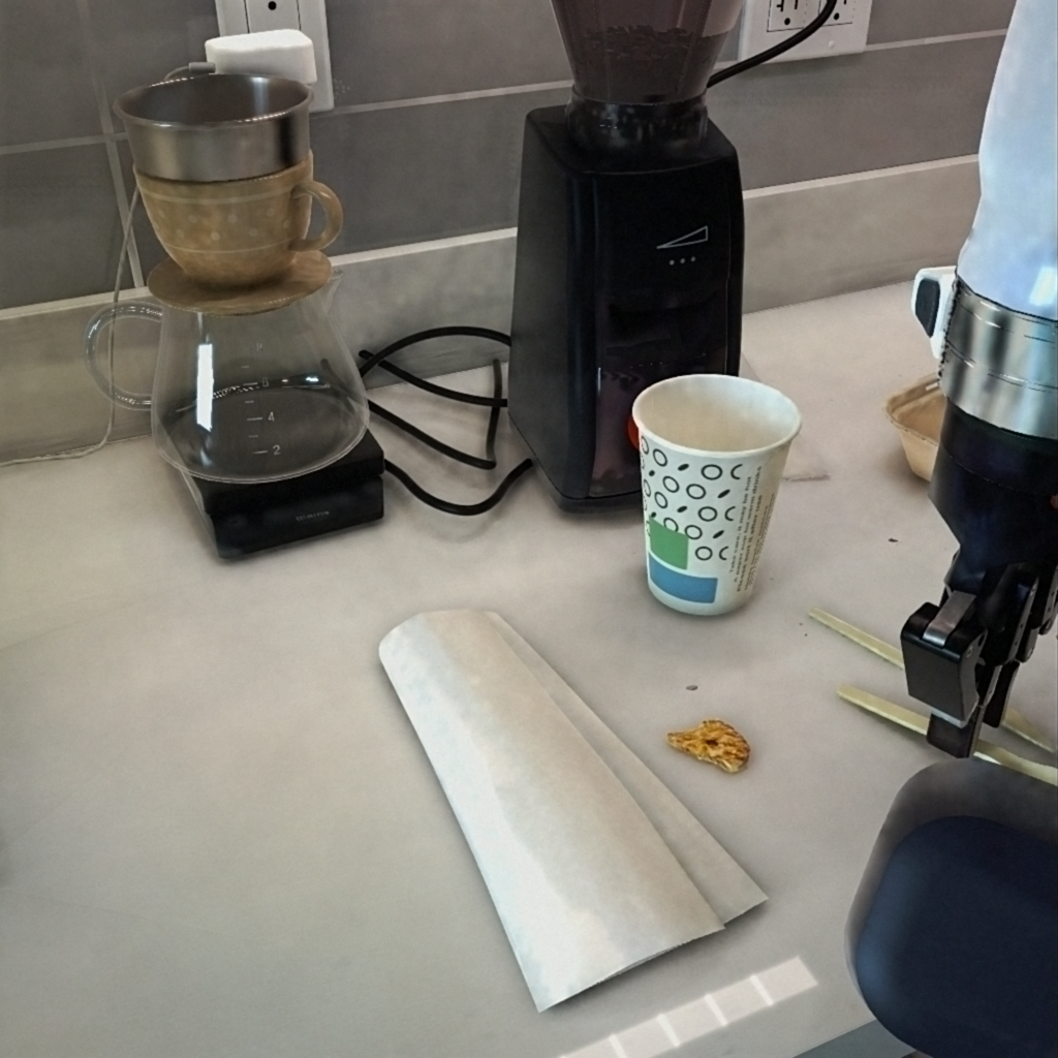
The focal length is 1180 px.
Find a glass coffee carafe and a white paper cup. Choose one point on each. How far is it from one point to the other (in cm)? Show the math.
Glass coffee carafe: pixel (296, 405), depth ≈ 71.1 cm
White paper cup: pixel (748, 431), depth ≈ 67.0 cm
Gap in the image plane ≈ 26.6 cm
Depth gap = 71.1 - 67.0 = 4.1 cm
Distance = sqrt(gap in the image plane^2 + depth gap^2) = sqrt(26.6^2 + 4.1^2) = 26.9 cm
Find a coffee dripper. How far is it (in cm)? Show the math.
Position in the image: (241, 229)
Edges: (159, 240), (341, 225)
Size in the image = sqrt((341 - 159)^2 + (240 - 225)^2) = 183 px
True size ≈ 10.6 cm
Distance = focal length * true size / size in the image = 1180 * 10.6 / 183 = 68.3 cm
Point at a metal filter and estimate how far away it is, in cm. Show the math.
Position in the image: (175, 119)
Edges: (126, 134), (308, 122)
Size in the image = sqrt((308 - 126)^2 + (134 - 122)^2) = 182 px
True size ≈ 9.8 cm
Distance = focal length * true size / size in the image = 1180 * 9.8 / 182 = 63.5 cm
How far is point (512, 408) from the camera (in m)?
0.820
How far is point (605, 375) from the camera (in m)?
0.699
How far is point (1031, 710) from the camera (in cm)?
60.5
